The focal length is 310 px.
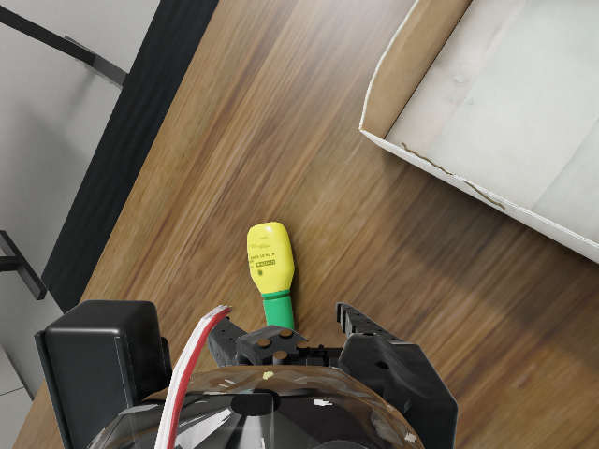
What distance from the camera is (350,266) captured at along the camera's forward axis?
0.249 metres

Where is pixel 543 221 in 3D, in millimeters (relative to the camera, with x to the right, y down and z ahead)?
(111, -1, 143)

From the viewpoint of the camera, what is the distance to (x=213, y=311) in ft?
0.216

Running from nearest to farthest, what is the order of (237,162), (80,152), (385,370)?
(385,370) < (237,162) < (80,152)

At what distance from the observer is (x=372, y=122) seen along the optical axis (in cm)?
19.8

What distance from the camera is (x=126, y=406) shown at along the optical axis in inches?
2.52

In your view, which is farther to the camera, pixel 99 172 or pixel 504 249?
pixel 99 172

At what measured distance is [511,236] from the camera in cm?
20.3

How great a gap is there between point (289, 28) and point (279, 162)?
0.121 meters

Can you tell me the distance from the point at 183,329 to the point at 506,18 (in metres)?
0.370

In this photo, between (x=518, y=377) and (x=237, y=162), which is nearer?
(x=518, y=377)

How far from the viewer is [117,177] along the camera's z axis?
858 millimetres

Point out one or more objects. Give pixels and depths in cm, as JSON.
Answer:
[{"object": "yellow bottle", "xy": [266, 248], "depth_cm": 25.4}]

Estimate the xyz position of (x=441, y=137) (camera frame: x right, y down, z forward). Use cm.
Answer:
(9.7, -6.0, 21.6)

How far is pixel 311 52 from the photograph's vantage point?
0.894 ft

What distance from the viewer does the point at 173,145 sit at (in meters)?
0.343

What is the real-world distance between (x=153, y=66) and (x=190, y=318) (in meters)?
0.749

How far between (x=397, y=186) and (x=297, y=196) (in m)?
0.084
